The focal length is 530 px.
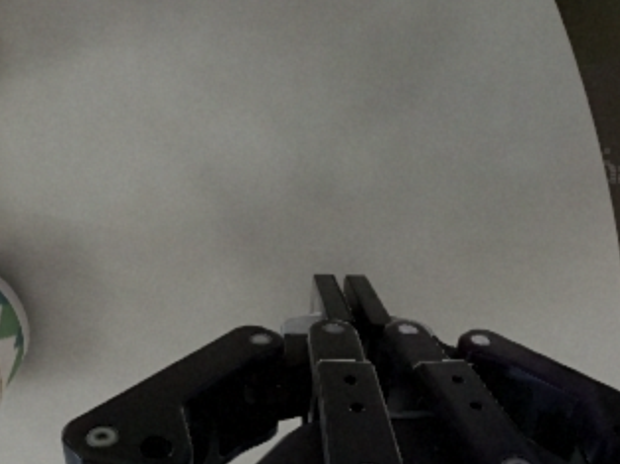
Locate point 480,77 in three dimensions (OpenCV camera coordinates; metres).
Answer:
(0.070, -0.062, 0.202)

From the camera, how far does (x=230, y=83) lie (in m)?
0.192

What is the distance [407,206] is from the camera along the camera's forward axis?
0.697 feet

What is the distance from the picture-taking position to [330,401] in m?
0.091

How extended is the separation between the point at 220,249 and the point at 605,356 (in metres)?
0.205

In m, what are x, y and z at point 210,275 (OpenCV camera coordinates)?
(-0.040, 0.017, 0.210)

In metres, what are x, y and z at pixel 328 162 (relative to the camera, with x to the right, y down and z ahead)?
(0.007, -0.027, 0.204)

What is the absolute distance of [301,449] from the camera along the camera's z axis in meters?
0.087

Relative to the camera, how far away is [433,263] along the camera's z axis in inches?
8.67

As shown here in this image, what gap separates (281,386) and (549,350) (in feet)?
0.571

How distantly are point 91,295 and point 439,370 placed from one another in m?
0.155

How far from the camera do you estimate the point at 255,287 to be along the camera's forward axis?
0.700 feet

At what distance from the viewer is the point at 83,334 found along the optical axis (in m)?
0.210

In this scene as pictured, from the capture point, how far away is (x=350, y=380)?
0.100 meters

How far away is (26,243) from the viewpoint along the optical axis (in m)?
0.197
